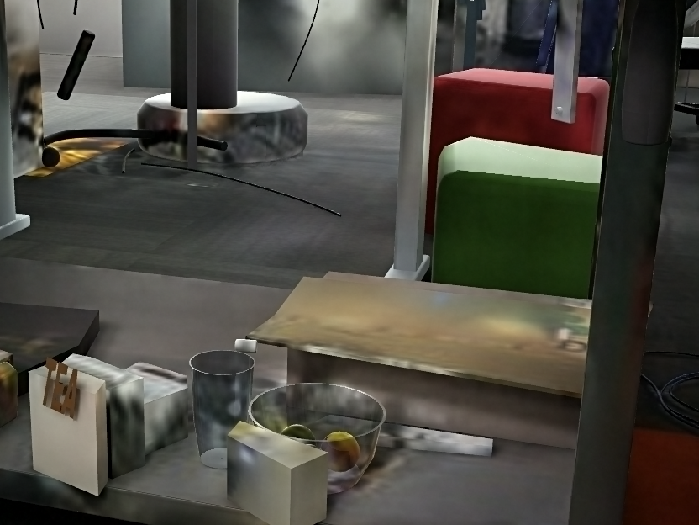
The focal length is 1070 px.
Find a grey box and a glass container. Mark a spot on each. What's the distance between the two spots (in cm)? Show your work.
Grey box: pixel (115, 424), depth ≈ 108.7 cm
Glass container: pixel (213, 387), depth ≈ 108.7 cm
Difference across the image ≈ 10.6 cm
Depth difference = 108.7 - 108.7 = 0.0 cm
Distance = sqrt(difference across the image^2 + depth difference^2) = sqrt(10.6^2 + 0.0^2) = 10.6 cm
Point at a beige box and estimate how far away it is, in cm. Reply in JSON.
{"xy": [264, 481], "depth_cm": 101.3}
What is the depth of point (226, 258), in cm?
240.8
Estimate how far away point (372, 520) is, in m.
1.03
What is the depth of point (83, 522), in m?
1.32
